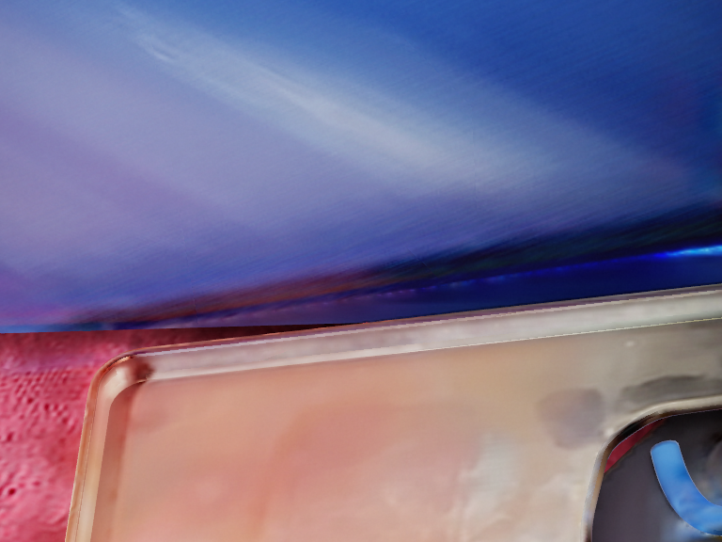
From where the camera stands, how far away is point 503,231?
1.662ft

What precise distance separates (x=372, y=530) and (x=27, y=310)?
0.299ft

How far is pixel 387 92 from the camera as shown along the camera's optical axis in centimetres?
48.1

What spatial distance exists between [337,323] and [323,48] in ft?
0.248

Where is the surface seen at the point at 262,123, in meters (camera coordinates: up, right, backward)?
(0.029, -0.019, -0.488)

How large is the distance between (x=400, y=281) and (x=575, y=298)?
0.037 m

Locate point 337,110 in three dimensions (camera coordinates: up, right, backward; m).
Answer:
(0.031, -0.005, -0.485)

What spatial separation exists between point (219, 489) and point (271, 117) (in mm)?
80

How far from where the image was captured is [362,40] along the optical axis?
1.549 feet

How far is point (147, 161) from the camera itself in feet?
1.626

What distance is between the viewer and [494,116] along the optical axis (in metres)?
0.485

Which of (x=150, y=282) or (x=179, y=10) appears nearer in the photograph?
(x=179, y=10)

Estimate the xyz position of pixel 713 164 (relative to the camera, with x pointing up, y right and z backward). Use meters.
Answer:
(0.021, 0.070, -0.492)

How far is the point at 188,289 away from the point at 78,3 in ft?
0.256

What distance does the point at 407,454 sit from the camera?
1.663ft

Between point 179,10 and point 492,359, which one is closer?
point 179,10

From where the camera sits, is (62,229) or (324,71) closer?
(324,71)

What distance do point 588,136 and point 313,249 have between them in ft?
0.209

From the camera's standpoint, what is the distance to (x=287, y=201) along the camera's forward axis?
0.502m

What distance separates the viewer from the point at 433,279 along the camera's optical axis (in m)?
0.517

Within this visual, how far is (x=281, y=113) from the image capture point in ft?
1.594
